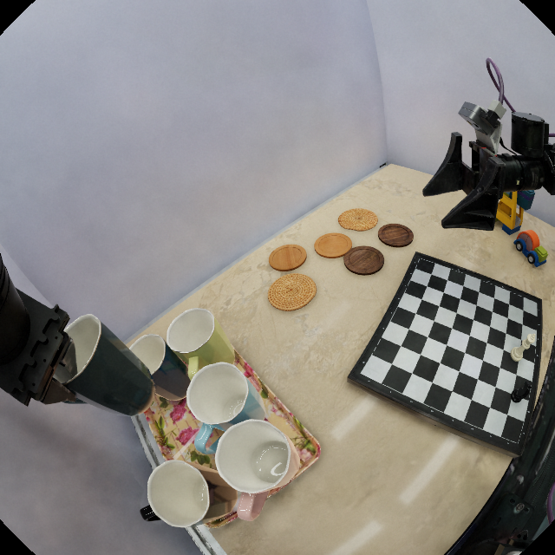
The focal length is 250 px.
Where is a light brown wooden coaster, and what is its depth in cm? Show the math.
Pixel: (339, 248)
Endpoints: (313, 245), (351, 245)
Apparent span = 351 - 313 = 38 px
Real span ≈ 9.1 cm
Distance = focal length * real span / apparent span = 250 * 9.1 / 38 = 59.9 cm
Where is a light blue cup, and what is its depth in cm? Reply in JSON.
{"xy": [230, 390], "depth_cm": 35.3}
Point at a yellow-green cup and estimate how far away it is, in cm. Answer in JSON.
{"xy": [190, 329], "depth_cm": 40.3}
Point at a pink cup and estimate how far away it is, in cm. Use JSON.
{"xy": [245, 458], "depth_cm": 27.6}
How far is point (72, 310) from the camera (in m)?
0.433
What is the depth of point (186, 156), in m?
0.465
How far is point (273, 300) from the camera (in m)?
0.509
